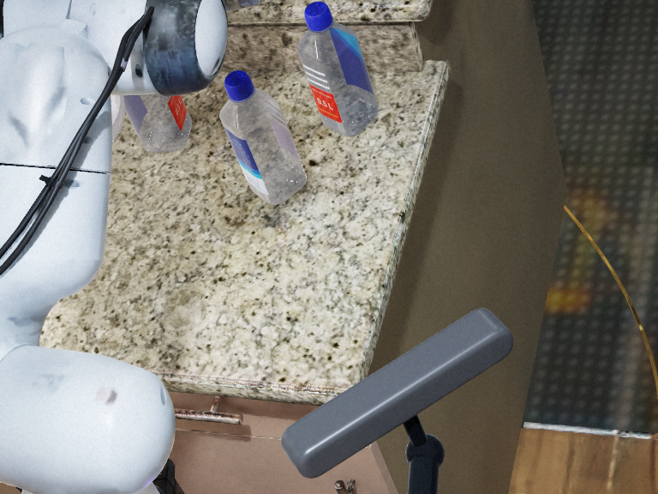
The z-distance from the camera to the empty water bottle near (255, 133) is 163 centimeters.
Measured point to point, the empty water bottle near (255, 133) and the spot at pixel (272, 385) are 29 centimeters apart.
From the camera's viewpoint, the closer of the spot at pixel (355, 291) and the spot at pixel (81, 218) is the spot at pixel (81, 218).
